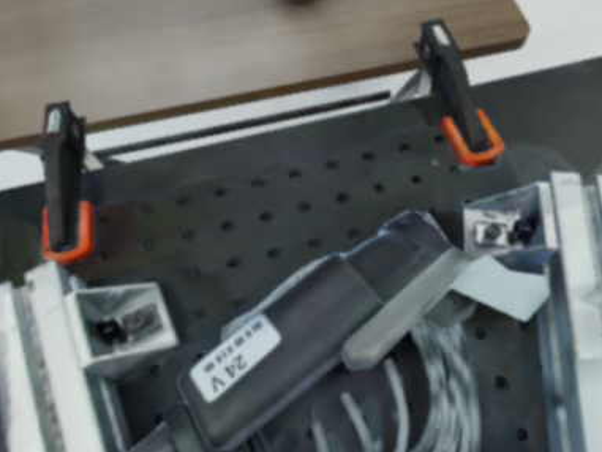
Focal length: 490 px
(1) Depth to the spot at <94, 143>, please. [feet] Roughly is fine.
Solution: 4
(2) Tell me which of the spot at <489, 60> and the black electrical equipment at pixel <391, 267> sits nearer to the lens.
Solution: black electrical equipment at pixel <391, 267>
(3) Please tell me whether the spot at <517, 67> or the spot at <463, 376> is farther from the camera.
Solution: spot at <517, 67>
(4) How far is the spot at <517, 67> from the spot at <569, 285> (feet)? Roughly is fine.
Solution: 4
